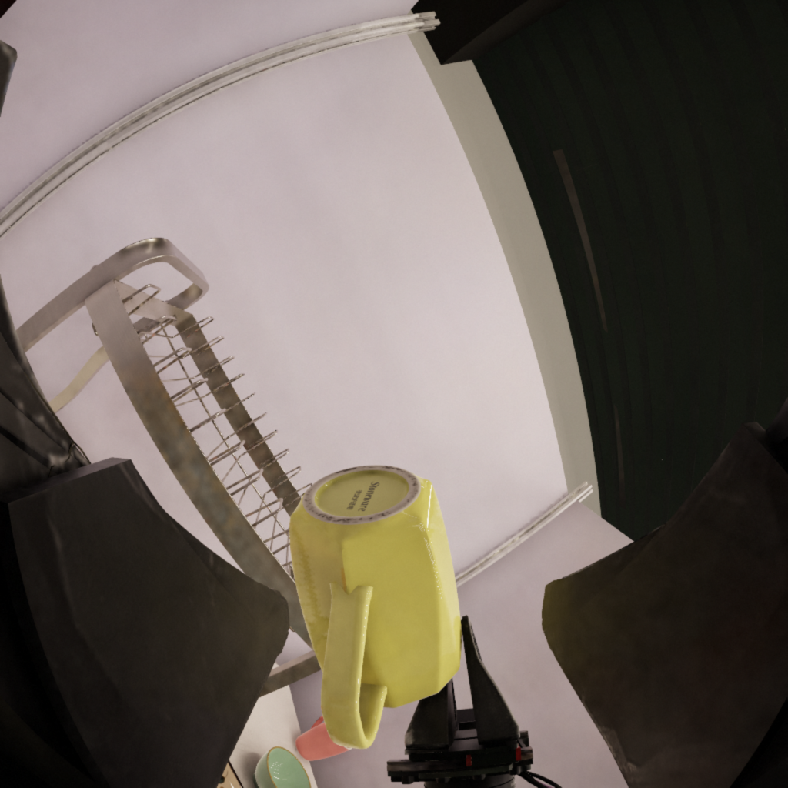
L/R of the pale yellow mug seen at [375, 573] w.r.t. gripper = left
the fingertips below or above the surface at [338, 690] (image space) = above
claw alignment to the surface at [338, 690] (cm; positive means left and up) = (2.7, -7.5)
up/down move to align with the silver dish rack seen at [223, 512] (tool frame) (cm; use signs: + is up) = -7.4
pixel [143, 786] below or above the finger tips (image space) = below
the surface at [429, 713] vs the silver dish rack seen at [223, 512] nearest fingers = surface at [429, 713]
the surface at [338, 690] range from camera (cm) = 12.1
